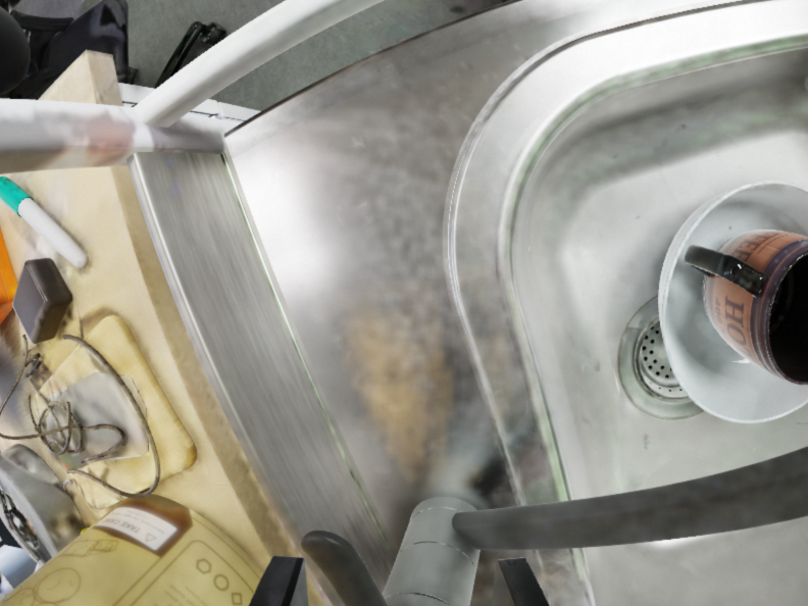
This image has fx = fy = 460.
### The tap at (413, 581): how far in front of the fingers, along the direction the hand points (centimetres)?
8.9 cm

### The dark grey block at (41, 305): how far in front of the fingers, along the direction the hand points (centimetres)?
16.9 cm

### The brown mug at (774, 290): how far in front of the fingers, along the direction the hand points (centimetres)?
10.6 cm

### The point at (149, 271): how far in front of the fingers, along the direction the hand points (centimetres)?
17.4 cm

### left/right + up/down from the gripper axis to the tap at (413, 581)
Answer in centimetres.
0.8 cm right and 6.0 cm down

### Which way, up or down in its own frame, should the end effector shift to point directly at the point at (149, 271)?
up

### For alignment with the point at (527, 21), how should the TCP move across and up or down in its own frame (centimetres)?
5.9 cm right and 19.5 cm up

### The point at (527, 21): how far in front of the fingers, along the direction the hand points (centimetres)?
8.6 cm

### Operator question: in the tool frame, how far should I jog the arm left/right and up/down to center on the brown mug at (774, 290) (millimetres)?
214 mm right and 76 mm up

